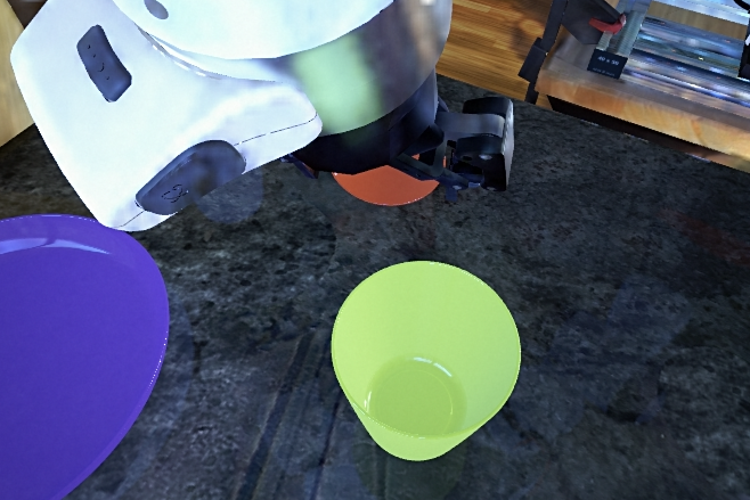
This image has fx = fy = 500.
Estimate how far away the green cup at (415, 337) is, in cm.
23.0
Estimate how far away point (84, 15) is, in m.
0.135
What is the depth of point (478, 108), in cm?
22.5
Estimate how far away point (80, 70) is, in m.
0.134
